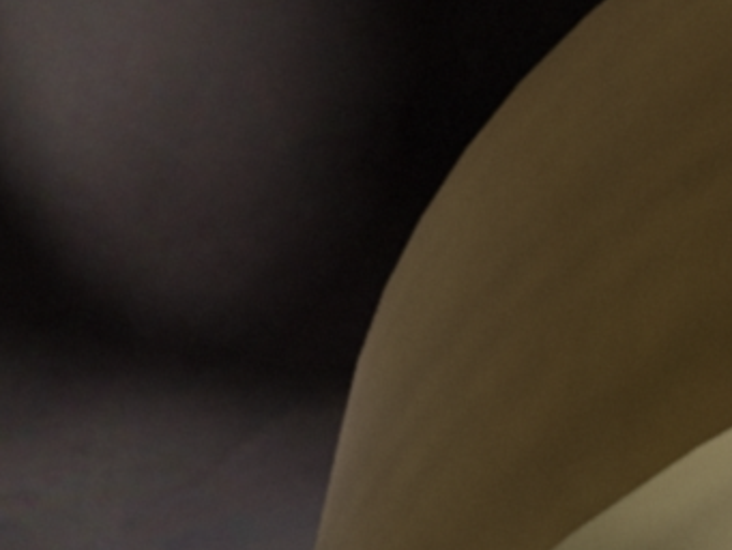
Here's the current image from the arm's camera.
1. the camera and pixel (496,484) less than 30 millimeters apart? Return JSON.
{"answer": false}
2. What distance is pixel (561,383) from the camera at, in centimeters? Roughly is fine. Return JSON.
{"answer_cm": 7}
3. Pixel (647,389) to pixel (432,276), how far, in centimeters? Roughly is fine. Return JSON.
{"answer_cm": 3}
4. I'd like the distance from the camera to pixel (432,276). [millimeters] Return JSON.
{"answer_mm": 98}
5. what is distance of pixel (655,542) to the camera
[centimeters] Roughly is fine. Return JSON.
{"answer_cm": 6}
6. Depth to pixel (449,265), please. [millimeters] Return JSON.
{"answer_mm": 95}
